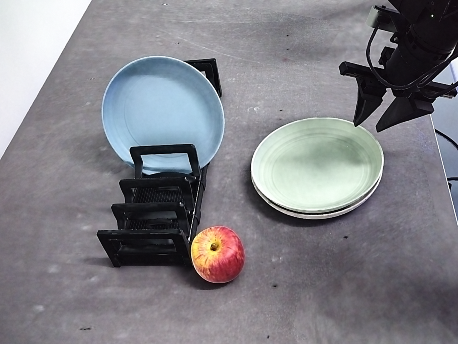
How do the red apple seen at (216, 265) and the green plate seen at (330, 178) compare, which is closer to the camera?
The red apple sits closer.
Please tell me the depth of the black plate rack seen at (140, 238) as seen from the camera. No need to be exact.
Maybe 68 centimetres.
What does the red apple seen at (216, 265) measure across? No need to be exact.
I'd say 7 centimetres.
Would a 40 centimetres slot accommodate the green plate seen at (330, 178) widthwise?
yes
